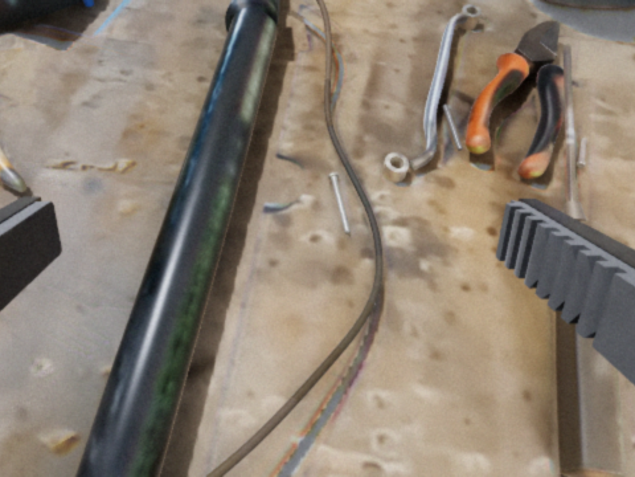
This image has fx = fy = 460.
[request] Depth to the silver ring spanner at pixel (470, 17), please. I need it in centimetres. Round it. Don't use digits.
[reply] thirty-nine centimetres
[request] Let me know the depth of the surface at (351, 451). I need it in centimetres. Round it. Don't use digits.
[reply] twenty-three centimetres
[request] Give me the range from the camera to the surface at (73, 45). I need it in centimetres. Round it. Don't use digits.
[reply] thirty-five centimetres
[request] Which has the larger depth value, the long black pole at pixel (122, 418) or the orange handled pliers at pixel (525, 54)?
[reply] the orange handled pliers
